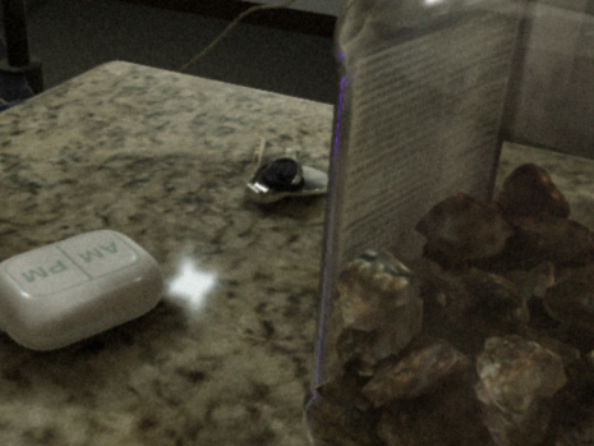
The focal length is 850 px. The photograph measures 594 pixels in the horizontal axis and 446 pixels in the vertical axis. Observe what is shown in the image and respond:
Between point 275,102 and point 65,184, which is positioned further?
point 275,102

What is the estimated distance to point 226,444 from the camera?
25.3cm

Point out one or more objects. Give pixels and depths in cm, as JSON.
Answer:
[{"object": "white case", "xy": [105, 262], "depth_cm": 29.6}]

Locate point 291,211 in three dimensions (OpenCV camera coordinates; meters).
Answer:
(-0.002, -0.005, 0.382)

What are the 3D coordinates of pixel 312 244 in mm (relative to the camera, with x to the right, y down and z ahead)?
(6, 9, 358)

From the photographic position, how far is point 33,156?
1.369 feet

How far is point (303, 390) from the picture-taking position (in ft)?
0.91

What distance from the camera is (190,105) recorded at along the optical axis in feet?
1.59

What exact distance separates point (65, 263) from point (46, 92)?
0.23 meters

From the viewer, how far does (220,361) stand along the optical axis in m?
0.29

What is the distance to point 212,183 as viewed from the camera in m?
0.40

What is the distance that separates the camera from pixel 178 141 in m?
0.44

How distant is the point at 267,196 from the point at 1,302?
0.462ft

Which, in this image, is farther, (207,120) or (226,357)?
(207,120)

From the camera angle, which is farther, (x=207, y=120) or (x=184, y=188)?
(x=207, y=120)

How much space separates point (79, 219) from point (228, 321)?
9.9 cm

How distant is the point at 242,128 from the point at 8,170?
12.7 cm

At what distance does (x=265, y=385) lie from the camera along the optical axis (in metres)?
0.28
